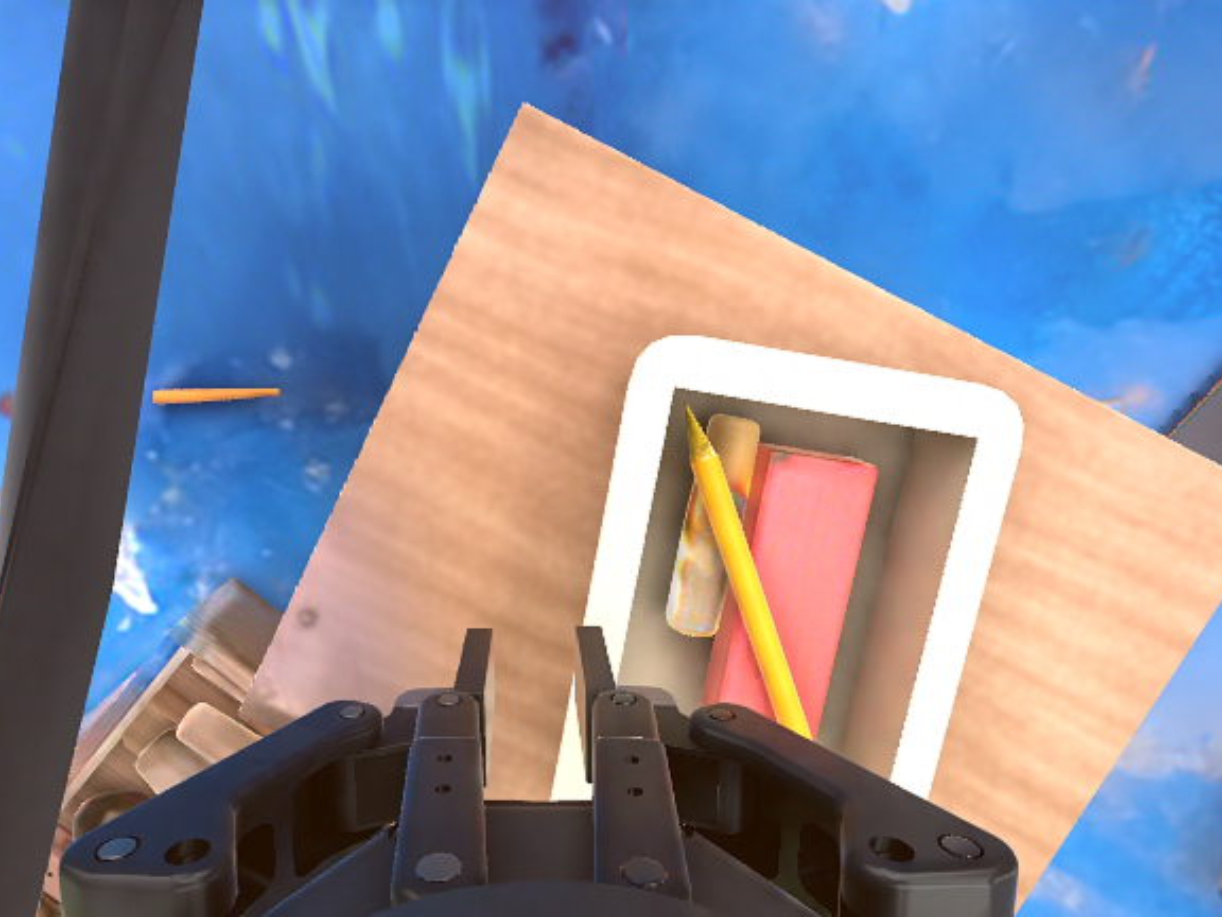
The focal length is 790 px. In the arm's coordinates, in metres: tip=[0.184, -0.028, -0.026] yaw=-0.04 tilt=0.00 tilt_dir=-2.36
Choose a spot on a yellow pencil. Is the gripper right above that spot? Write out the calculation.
Yellow pencil: pixel (741, 569)
Where the gripper would land: (532, 582)
Gap right in the image: about 0.062 m
Gap up in the image: about 0.015 m
Image right, in the arm's axes = (cos(yaw), sin(yaw)) = (cos(-0.04), sin(-0.04)) = (0.999, -0.040)
Image up, in the arm's axes = (-sin(yaw), cos(yaw)) = (0.040, 0.999)
Move = gap right * image right + gap up * image up = 0.062 * (0.999, -0.040) + 0.015 * (0.040, 0.999) = (0.063, 0.013) m
Goal = tip + move = (0.184, -0.028) + (0.063, 0.013) = (0.247, -0.015) m
Distance to move = sqrt(0.063^2 + 0.013^2) = 0.064 m
Lined up (within 0.02 m)? 0.064 >= 0.02, so no
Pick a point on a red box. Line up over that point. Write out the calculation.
Red box: pixel (805, 567)
Where the gripper would land: (532, 582)
Gap right in the image: about 0.085 m
Gap up in the image: about 0.012 m
Image right, in the arm's axes = (cos(yaw), sin(yaw)) = (cos(-0.04), sin(-0.04)) = (0.999, -0.040)
Image up, in the arm's axes = (-sin(yaw), cos(yaw)) = (0.040, 0.999)
Move = gap right * image right + gap up * image up = 0.085 * (0.999, -0.040) + 0.012 * (0.040, 0.999) = (0.085, 0.009) m
Goal = tip + move = (0.184, -0.028) + (0.085, 0.009) = (0.269, -0.019) m
Distance to move = sqrt(0.085^2 + 0.009^2) = 0.085 m
Lined up to begin with (within 0.02 m)? 0.085 >= 0.02, so no
